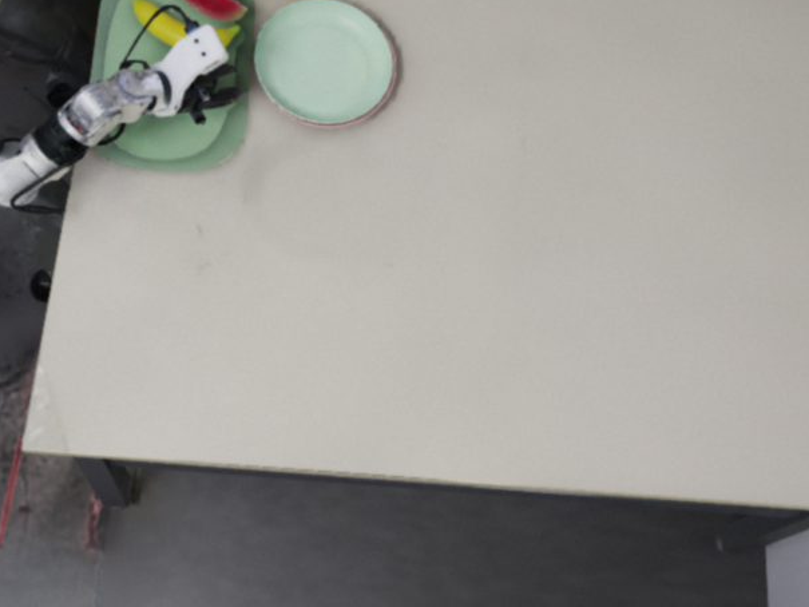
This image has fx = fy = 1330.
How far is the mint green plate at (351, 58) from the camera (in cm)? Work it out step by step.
Physical span: about 19.3 cm
Edge pixels: (254, 61), (392, 61)
Span in the image = 392 - 254 = 138 px
Depth = focal length * physical span / span in the image = 1330 * 19.3 / 138 = 186.0 cm
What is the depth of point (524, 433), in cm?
169.2
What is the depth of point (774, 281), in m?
1.826
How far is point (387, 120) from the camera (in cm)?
184.8
